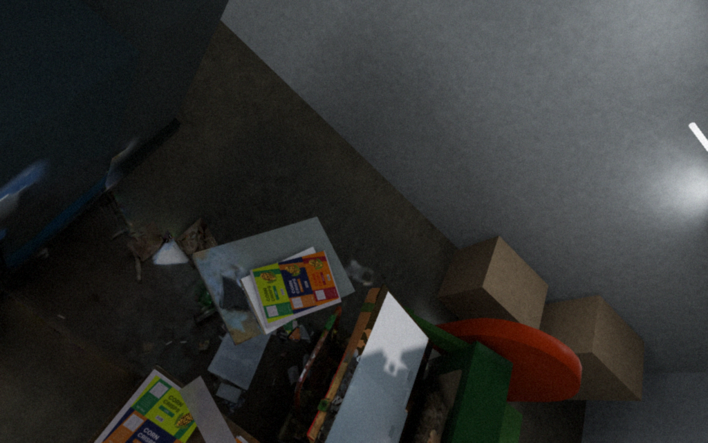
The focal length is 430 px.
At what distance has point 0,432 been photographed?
2.137 metres

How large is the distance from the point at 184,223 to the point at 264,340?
97.9 cm

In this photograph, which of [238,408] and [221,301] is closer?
[221,301]

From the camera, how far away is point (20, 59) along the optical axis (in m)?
1.358

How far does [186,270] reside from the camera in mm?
2867

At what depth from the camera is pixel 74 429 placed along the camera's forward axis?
229.7cm

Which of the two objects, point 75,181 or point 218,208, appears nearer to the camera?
point 75,181

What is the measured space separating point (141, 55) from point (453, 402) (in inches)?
94.10

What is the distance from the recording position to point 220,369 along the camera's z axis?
109.68 inches

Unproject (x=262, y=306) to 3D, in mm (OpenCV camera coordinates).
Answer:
(-472, 436, 2216)

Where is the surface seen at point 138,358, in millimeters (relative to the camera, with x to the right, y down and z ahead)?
(-1281, 812, 2561)

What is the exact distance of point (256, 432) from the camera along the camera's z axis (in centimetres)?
279.6

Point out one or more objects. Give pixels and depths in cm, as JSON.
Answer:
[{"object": "white panel", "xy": [381, 360], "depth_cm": 247.3}, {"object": "red rail", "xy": [336, 314], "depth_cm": 251.0}]

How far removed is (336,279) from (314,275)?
17.4 centimetres

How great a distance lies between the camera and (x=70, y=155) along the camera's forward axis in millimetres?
1776

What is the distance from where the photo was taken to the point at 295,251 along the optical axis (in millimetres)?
2465

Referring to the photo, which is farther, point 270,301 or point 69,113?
point 270,301

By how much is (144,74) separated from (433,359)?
251.0 cm
